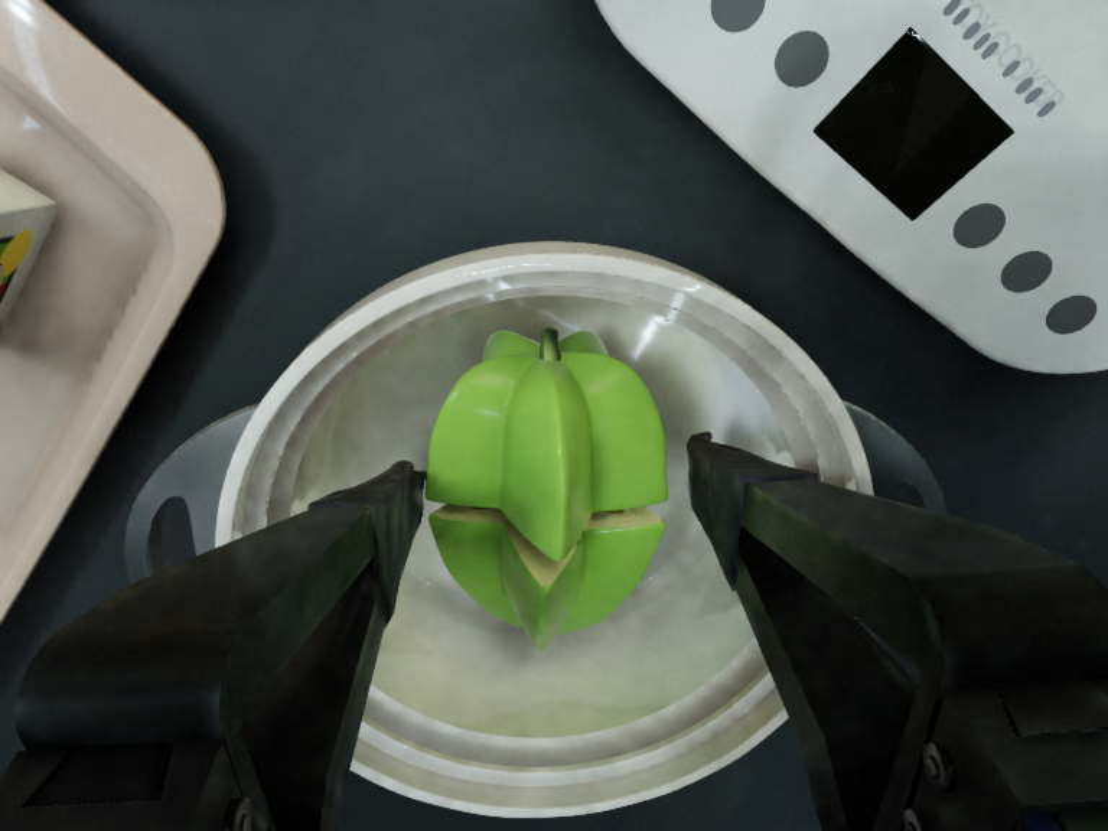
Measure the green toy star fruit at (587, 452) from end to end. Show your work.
True span ~ 4.8 cm
Edge pixels: (451, 388), (667, 491)
Span in pixels = sqrt((667 - 451)**2 + (491 - 388)**2) = 239 px
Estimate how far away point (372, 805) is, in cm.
21.7
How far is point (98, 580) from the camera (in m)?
0.182
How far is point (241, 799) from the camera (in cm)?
7.1
